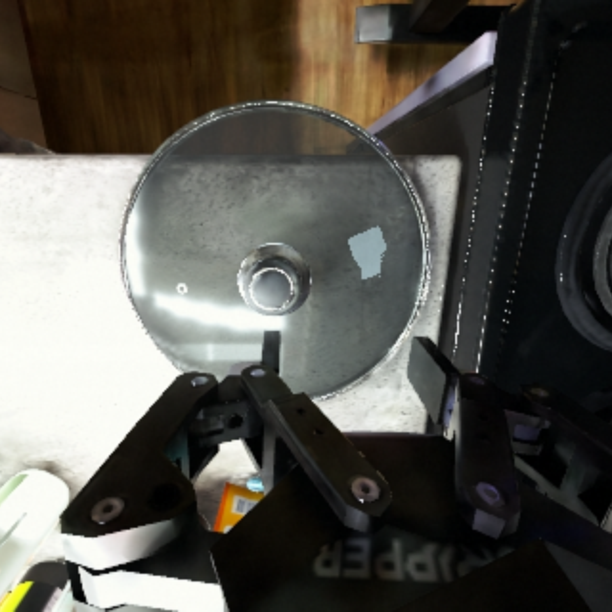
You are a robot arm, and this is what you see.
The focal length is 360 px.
- Test item: indicate whether the surface at (586, 69) is located left or right of the gripper.
A: left B: right
- B: right
- Does the surface at (584, 314) sit on the left-hand side of the gripper in this picture?
A: Yes B: No
- B: No
- How far ahead of the fingertips is the surface at (586, 69), measured along the gripper's pointing direction?
A: 187 mm B: 101 mm C: 345 mm
- B: 101 mm
